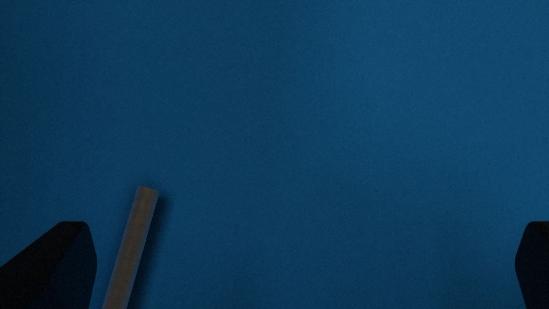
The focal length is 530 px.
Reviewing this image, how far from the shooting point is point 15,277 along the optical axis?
0.070m

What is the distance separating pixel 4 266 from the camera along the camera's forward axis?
0.237 ft

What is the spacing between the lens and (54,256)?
74 mm

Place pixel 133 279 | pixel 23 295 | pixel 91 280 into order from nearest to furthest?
pixel 23 295 < pixel 91 280 < pixel 133 279

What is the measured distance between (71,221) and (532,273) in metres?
0.073

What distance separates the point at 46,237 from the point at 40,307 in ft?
0.043

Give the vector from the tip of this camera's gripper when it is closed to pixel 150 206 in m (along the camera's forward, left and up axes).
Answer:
(0.052, 0.038, 0.001)

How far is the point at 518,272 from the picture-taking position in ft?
0.290

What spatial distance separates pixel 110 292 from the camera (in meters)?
0.134

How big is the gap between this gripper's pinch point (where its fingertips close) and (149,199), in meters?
0.064

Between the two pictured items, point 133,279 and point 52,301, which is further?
point 133,279

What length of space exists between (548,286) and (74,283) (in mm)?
71

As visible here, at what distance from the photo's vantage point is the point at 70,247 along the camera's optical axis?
0.078 meters

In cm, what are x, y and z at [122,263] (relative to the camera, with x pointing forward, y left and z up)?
(13.5, 3.9, -2.8)

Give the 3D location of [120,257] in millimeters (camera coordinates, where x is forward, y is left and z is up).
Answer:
(136, 40, -27)

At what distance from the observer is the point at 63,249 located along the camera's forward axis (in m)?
0.076

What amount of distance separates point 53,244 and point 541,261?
0.241 ft

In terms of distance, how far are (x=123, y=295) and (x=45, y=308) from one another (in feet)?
0.216

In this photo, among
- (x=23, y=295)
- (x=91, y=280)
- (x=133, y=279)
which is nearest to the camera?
(x=23, y=295)

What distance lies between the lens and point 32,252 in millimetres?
75

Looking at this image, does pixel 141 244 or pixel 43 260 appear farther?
pixel 141 244

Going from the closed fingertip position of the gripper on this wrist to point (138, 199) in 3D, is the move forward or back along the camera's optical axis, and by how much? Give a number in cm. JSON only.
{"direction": "forward", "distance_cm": 5.1}

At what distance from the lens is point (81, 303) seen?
0.082 m

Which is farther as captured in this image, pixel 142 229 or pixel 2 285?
pixel 142 229

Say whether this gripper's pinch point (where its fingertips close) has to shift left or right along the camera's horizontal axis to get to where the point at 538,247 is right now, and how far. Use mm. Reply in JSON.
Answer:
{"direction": "right", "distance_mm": 35}

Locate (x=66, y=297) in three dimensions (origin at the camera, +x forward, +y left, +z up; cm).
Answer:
(7.6, 3.0, -2.1)

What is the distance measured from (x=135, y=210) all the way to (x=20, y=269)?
6.8cm
